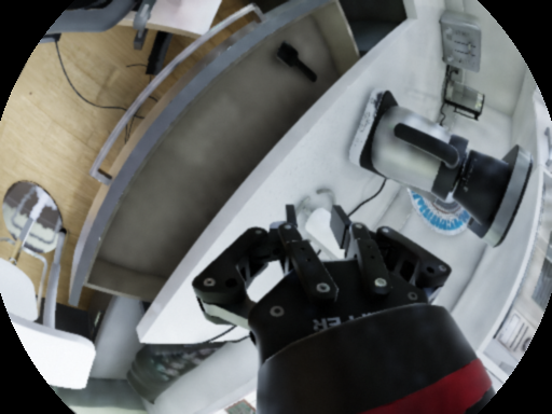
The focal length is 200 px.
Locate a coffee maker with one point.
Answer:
[423,148]

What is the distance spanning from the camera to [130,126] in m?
0.765

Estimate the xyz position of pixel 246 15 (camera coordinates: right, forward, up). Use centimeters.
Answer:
(-17.1, 75.9, 110.1)

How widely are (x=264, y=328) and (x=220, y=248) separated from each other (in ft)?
0.827

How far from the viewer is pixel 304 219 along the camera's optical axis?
0.401 m

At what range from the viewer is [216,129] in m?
0.354

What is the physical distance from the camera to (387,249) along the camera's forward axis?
0.392 ft

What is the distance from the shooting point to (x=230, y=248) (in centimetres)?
10.2

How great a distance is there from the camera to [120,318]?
64.9 centimetres

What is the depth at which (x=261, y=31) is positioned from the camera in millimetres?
195

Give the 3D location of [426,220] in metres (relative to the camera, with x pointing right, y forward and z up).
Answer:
(0.562, 0.595, -0.050)

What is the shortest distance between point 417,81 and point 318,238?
614 mm

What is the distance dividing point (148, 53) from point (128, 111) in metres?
0.878

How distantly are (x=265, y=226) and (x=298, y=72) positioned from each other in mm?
354

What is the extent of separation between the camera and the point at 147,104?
0.762 metres

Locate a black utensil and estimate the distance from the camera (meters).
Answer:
(286, 50), 0.329 meters

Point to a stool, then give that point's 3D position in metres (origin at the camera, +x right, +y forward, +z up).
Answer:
(51, 224), at (-1.302, 0.611, -0.103)

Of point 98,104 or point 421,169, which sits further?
point 98,104

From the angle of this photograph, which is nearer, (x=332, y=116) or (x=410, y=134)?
(x=410, y=134)

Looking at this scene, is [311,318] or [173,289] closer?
[311,318]
